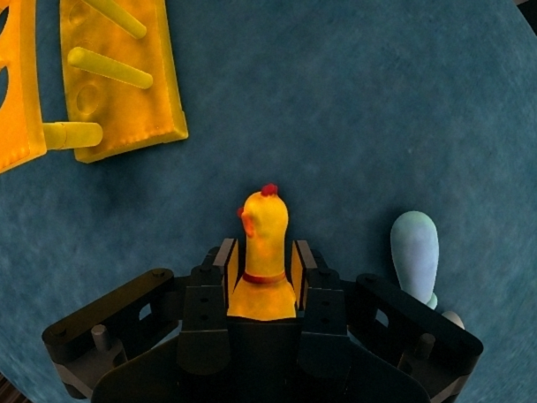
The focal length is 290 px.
Query: The yellow test tube rack at x=109, y=91 sideways from the fingers: how far (cm)? Answer in a sentence.
Result: The side offset from the fingertips to the yellow test tube rack at x=109, y=91 works out to 9.1 cm left.
Query: The gripper should point straight at the point at x=232, y=299. How far must it move in each in-plane direction (cm)? Answer in a sentence.
Result: Lining up the fingers on the point at x=232, y=299 means moving them 1.9 cm left and 3.0 cm down.
Query: In the image, to point at the yellow test tube rack at x=109, y=91, up or down for the end effector? Answer in a sentence.
Result: The gripper, to aim squarely at the yellow test tube rack at x=109, y=91, must move in the image up.
Query: How much approach distance remains between the fingertips and the yellow test tube rack at x=109, y=91 (cm)? Answer in a sentence.
Result: The axial distance from the jaws to the yellow test tube rack at x=109, y=91 is 1.4 cm.
Query: Should the gripper go up or down in the onboard camera view so it's aimed squarely at the point at x=309, y=162? Answer in a sentence.
Result: For the jaws to point directly at the point at x=309, y=162, the camera frame direction is up.
Query: how far do the fingers have to go forward to get to the point at x=197, y=74
In cm, please. Answer in a sentence.
Result: Looking down the gripper's axis, the fingertips are behind the point at x=197, y=74 by 2.9 cm.
